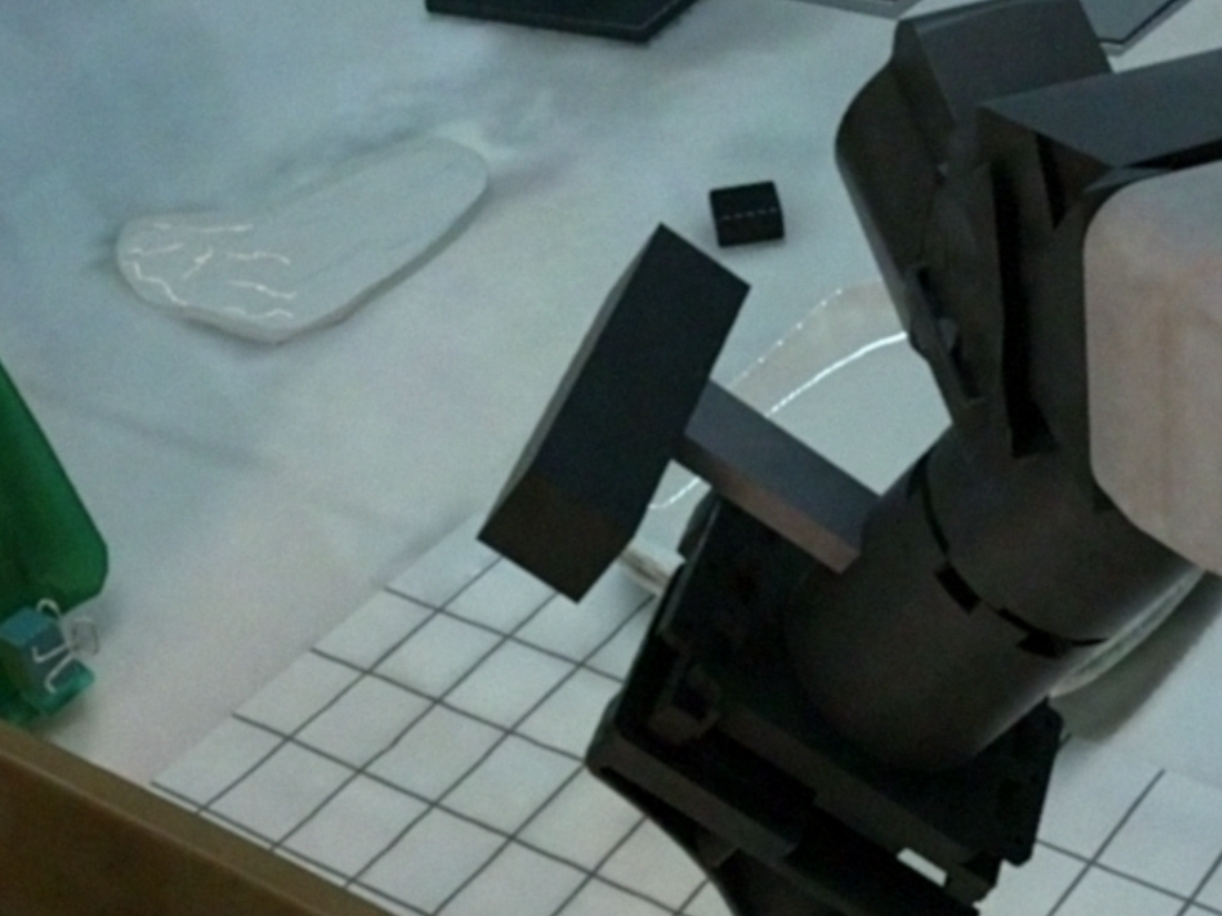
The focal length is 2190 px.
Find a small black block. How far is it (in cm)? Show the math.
Pixel: (738, 202)
Edge pixels: (710, 219), (782, 208)
Size in the image = √((782 − 710)² + (219 − 208)²) = 73 px
True size ≈ 3.8 cm
Distance = focal length × true size / size in the image = 2190 × 3.8 / 73 = 114.0 cm
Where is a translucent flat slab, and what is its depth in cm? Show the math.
Pixel: (379, 221)
Edge pixels: (142, 301), (488, 201)
Size in the image = √((488 − 142)² + (301 − 201)²) = 360 px
True size ≈ 19.3 cm
Distance = focal length × true size / size in the image = 2190 × 19.3 / 360 = 117.4 cm
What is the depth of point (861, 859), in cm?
50.0
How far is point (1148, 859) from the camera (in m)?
0.81
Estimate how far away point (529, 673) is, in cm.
91.3
